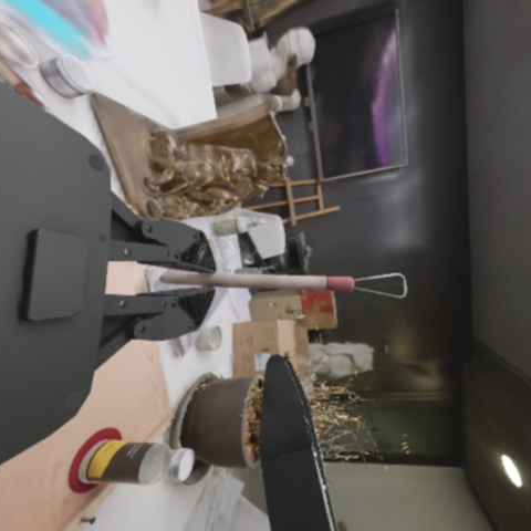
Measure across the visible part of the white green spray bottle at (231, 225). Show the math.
Actual size: about 23.8 cm
Edge pixels: (210, 229), (265, 220)
Apparent size = sqrt((265 - 210)^2 + (229 - 220)^2) = 56 px
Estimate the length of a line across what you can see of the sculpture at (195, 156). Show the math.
Actual size: about 56.7 cm
Edge pixels: (108, 155), (286, 159)
Apparent size = sqrt((286 - 108)^2 + (159 - 155)^2) = 178 px
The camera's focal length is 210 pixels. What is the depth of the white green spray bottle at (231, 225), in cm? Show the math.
Depth = focal length * actual size / apparent size = 210 * 23.8 / 56 = 89.2 cm
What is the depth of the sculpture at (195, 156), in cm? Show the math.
Depth = focal length * actual size / apparent size = 210 * 56.7 / 178 = 66.9 cm
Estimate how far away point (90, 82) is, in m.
0.426
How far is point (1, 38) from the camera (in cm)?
34.0
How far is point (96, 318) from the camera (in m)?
0.063
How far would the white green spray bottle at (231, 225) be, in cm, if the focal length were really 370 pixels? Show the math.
Depth = focal length * actual size / apparent size = 370 * 23.8 / 56 = 157.2 cm
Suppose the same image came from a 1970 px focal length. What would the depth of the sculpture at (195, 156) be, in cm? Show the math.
Depth = focal length * actual size / apparent size = 1970 * 56.7 / 178 = 627.5 cm
